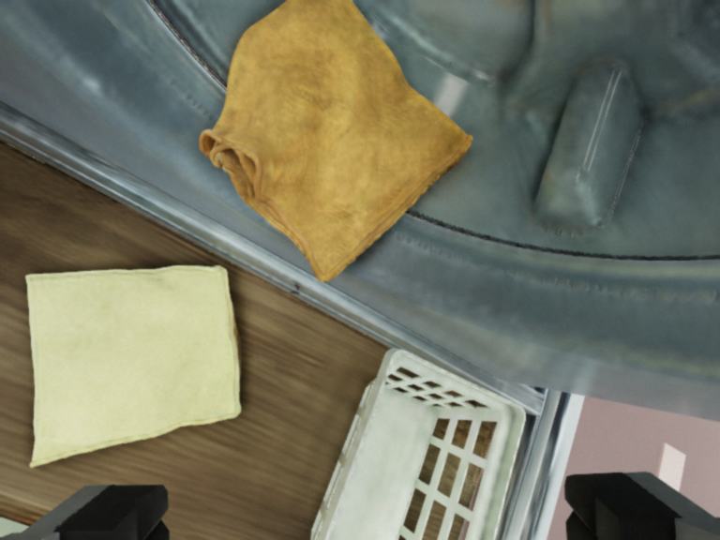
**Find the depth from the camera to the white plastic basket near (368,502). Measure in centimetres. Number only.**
27.6

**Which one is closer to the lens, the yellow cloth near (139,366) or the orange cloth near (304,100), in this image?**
orange cloth

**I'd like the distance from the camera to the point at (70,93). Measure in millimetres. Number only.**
147

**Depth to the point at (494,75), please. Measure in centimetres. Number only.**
20.7

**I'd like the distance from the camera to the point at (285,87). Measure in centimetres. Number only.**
15.8

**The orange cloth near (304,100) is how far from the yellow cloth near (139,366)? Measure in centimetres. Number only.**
17.5

